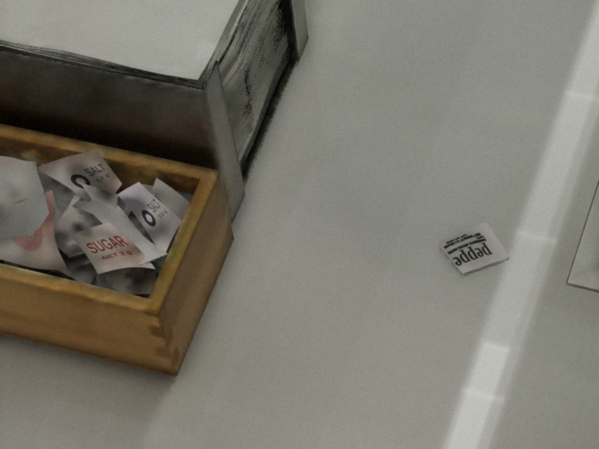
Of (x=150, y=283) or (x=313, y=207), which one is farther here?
(x=313, y=207)

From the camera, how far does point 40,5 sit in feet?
2.818

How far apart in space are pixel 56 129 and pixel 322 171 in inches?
5.80

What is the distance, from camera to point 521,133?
910 millimetres

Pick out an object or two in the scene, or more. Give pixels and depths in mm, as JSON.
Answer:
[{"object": "small printed square", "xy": [481, 245], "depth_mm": 867}, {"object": "sugar packet", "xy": [119, 252], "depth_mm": 819}, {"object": "salt packet", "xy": [147, 205], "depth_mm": 829}]

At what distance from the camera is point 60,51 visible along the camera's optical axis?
838mm

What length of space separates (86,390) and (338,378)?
0.129 meters

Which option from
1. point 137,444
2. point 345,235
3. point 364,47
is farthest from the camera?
point 364,47

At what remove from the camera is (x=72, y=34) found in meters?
0.841

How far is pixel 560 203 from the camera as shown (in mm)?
881

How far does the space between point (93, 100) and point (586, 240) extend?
0.266m

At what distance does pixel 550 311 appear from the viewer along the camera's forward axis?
2.765 ft

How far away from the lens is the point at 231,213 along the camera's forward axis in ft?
2.911

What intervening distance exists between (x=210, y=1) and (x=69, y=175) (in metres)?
0.115

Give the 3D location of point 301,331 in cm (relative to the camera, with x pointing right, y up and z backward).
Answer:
(0.1, -5.5, -85.0)

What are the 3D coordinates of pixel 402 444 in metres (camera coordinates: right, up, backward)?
(0.051, -0.108, -0.807)

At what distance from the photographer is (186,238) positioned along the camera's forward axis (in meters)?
0.816

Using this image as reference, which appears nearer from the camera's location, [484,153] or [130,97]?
[130,97]
